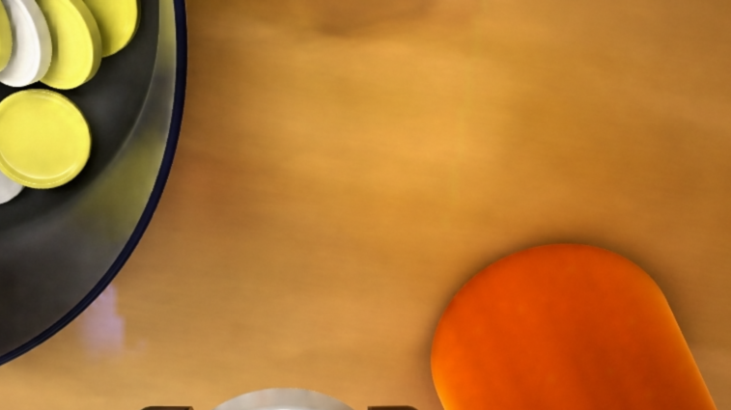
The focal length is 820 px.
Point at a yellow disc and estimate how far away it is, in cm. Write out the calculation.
Position in the image: (29, 131)
Opposite edges: (39, 88), (39, 188)
Size in the image = 188 - 88 = 100 px
True size ≈ 2.6 cm
Distance from the camera = focal length * true size / size in the image = 820 * 2.6 / 100 = 21.3 cm
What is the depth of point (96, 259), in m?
0.191
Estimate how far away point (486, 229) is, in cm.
24.5
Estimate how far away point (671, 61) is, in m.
0.224
